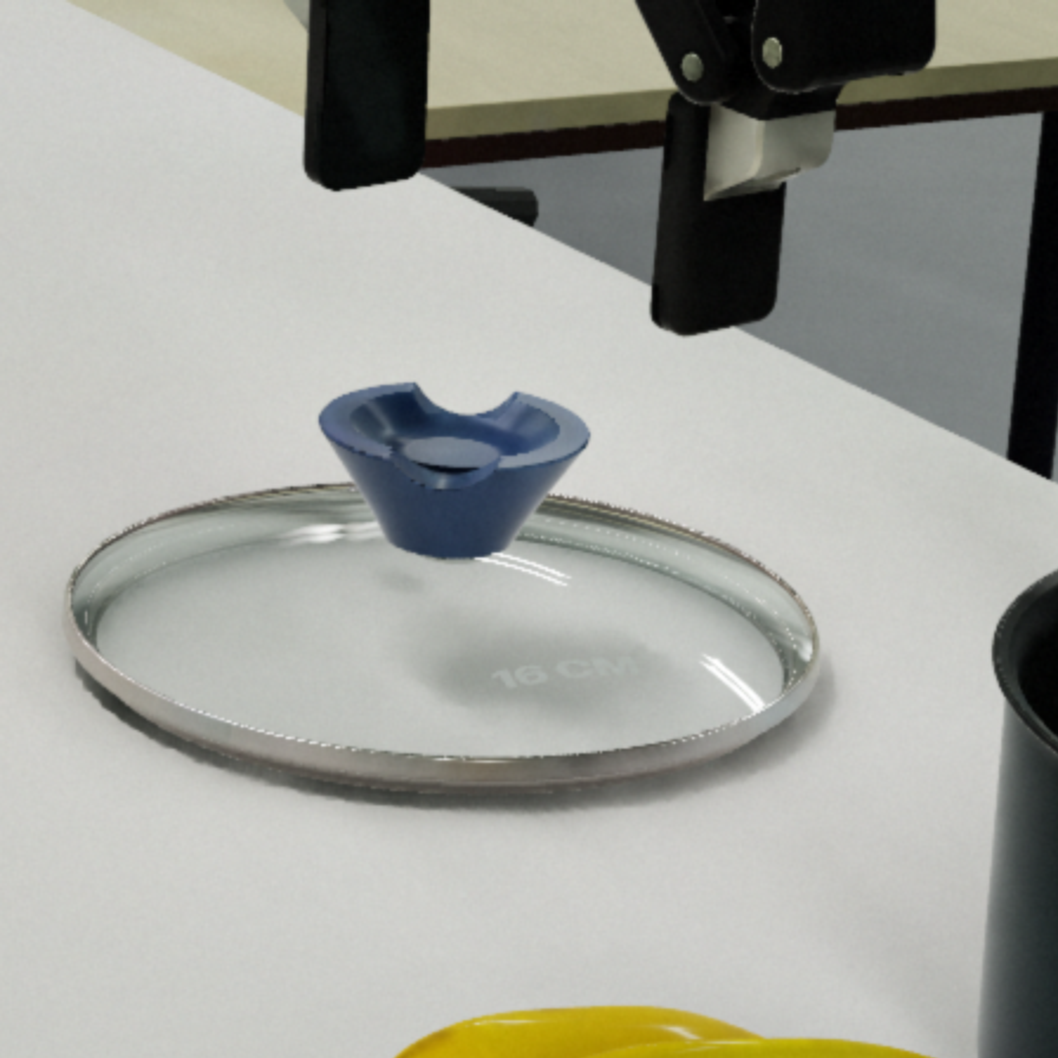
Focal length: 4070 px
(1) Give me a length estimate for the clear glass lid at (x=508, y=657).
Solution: roughly 16.9 centimeters
